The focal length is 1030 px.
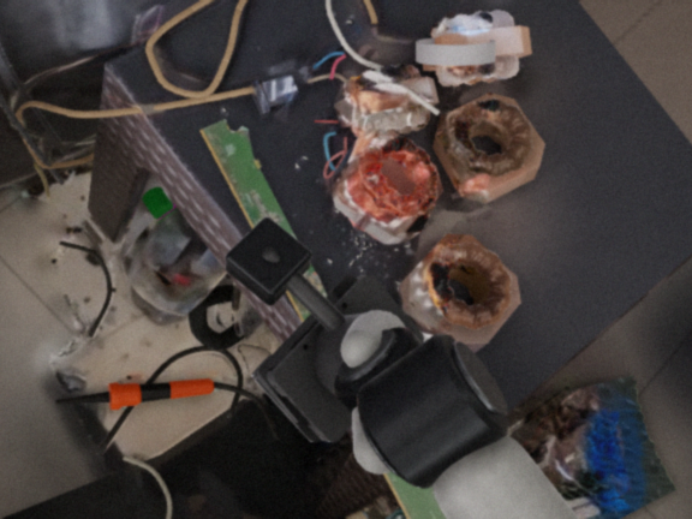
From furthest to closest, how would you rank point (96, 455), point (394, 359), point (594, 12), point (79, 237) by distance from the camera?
point (594, 12) > point (79, 237) > point (96, 455) > point (394, 359)

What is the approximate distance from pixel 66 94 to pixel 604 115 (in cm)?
57.7

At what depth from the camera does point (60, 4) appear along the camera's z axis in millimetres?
971

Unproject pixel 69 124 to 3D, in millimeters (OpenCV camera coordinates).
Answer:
(-317, -155, 1189)

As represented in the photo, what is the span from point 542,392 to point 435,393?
928 mm

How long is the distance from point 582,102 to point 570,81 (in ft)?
0.09

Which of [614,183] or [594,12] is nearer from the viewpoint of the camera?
[614,183]

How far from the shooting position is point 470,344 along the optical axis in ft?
3.03

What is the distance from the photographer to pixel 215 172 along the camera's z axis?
955 millimetres

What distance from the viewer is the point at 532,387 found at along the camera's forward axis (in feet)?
3.19

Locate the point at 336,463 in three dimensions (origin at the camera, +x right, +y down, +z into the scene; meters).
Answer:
(-0.011, 0.258, 1.310)

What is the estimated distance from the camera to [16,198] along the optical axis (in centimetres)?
134.4

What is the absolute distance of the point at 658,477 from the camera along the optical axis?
1382mm

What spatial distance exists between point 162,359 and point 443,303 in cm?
51.7

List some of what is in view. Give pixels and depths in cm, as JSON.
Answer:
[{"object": "tan cable", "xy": [288, 90], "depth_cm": 97.7}, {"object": "long green circuit board", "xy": [242, 173], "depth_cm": 95.9}, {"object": "copper coil", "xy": [377, 191], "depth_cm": 91.1}]

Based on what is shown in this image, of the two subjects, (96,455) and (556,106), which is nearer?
(556,106)

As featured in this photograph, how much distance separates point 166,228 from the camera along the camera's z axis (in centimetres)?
124.9

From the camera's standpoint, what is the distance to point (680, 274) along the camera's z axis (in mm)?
1514
